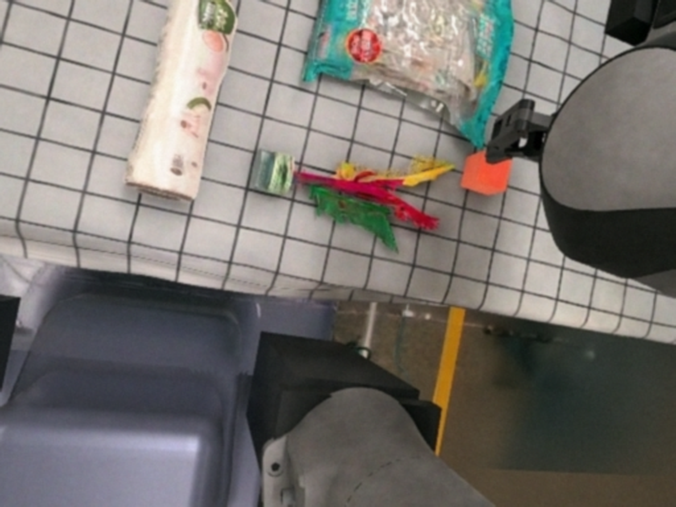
Is the colourful feather shuttlecock at (363, 185) further away from the camera than the white bottle at (164, 143)? Write 1 for yes and 0 for no. -> 1
For this image, determine the depth of point (41, 244). Measure in meters. -> 0.463 m.
How far from the camera would you say point (634, 4) is? Measure in meters. -> 0.318 m.
How far does point (231, 268) lie from the point of view of this shot? Measure in meters. -> 0.491 m.
How far is point (85, 427) from me, looking through this camera? Measure in meters. -> 0.431 m.
